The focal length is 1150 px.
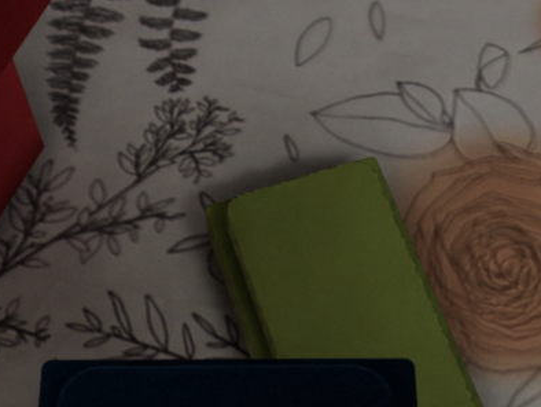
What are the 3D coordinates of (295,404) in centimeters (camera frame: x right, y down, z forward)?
(0.2, 1.6, 9.0)

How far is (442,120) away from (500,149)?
0.012 meters

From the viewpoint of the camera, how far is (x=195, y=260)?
0.675 ft

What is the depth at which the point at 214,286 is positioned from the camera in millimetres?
203

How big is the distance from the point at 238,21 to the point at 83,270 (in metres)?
0.061

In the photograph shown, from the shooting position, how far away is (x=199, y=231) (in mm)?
208

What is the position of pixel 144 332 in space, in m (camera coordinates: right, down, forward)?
(-0.022, 0.022, 0.199)

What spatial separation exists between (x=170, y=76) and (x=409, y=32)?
0.048 metres

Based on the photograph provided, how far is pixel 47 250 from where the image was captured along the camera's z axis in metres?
0.207

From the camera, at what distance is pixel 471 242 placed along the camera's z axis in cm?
20.7

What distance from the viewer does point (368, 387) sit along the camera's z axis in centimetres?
9.1

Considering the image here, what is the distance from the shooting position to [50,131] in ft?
0.718

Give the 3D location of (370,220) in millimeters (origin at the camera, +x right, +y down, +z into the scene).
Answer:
(17, 3, 193)

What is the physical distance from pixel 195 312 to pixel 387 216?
0.124ft

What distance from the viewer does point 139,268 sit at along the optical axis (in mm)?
205

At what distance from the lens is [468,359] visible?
0.645 feet
